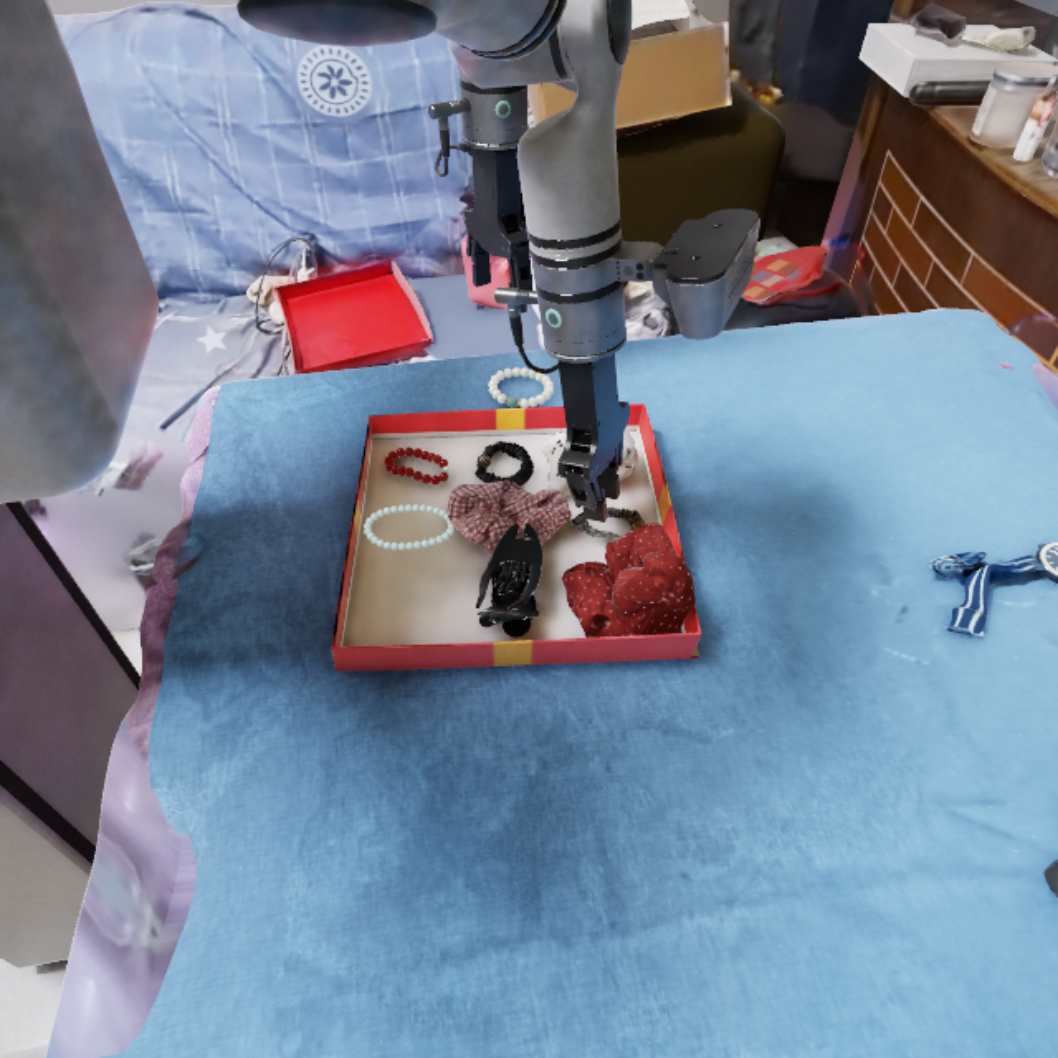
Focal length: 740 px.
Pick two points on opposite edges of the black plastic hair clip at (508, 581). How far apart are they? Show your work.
Actual span ≈ 8.9 cm
Edges: (505, 632), (513, 524)
Span in the image = √((513 - 505)² + (632 - 524)²) = 108 px
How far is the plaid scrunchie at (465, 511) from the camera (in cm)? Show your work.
Actual span ≈ 10.1 cm
Edges: (451, 522), (570, 509)
Span in the image = √((570 - 451)² + (522 - 509)²) = 120 px
Depth = focal length · actual span / span in the image = 740 · 10.1 / 120 = 62.3 cm
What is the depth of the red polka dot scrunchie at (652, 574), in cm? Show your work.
Actual span ≈ 8.7 cm
Edges: (580, 623), (684, 563)
Span in the image = √((684 - 580)² + (623 - 563)²) = 120 px
Depth = focal length · actual span / span in the image = 740 · 8.7 / 120 = 53.6 cm
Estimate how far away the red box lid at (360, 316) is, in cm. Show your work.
Actual span ≈ 26.1 cm
Edges: (288, 335), (419, 302)
Span in the image = √((419 - 288)² + (335 - 302)²) = 135 px
Depth = focal length · actual span / span in the image = 740 · 26.1 / 135 = 143.1 cm
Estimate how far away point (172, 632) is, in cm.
55.7
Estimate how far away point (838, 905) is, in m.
0.437
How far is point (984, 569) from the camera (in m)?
0.589
